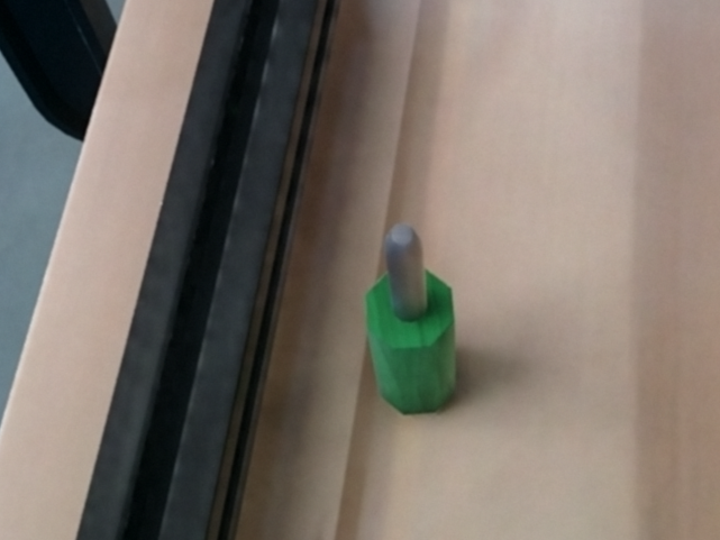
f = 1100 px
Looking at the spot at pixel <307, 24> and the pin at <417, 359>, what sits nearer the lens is the pin at <417, 359>.
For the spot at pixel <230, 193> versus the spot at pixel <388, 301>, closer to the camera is the spot at pixel <388, 301>.
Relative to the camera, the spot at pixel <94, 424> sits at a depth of 7.6 inches.
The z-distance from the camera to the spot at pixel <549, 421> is 7.3 inches.
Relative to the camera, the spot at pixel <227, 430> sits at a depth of 6.6 inches.
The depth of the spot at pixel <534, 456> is 7.2 inches.
